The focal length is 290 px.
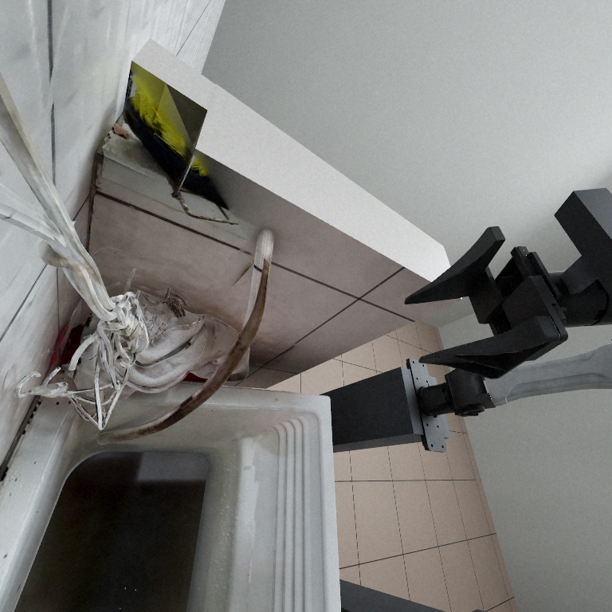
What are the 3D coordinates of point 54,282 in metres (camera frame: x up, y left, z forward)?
(0.020, 0.216, 0.249)

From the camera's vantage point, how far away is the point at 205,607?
18.32 inches

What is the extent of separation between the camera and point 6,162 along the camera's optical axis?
0.119 metres

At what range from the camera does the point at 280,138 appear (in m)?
0.324

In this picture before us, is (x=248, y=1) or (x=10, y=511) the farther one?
(x=248, y=1)

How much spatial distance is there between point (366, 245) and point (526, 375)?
0.405 metres

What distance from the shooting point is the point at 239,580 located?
46.5 centimetres

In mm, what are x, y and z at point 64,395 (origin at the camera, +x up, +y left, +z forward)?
(-81, 219, 263)

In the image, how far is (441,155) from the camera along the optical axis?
147.8 cm

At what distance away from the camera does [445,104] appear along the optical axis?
1278mm

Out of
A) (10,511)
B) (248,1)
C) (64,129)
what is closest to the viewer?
(64,129)

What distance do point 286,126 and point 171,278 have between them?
1.258m

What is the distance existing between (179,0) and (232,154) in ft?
0.723

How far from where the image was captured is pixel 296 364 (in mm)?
693

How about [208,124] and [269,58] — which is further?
[269,58]

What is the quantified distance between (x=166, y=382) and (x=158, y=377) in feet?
0.047

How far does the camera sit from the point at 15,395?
20.4 cm
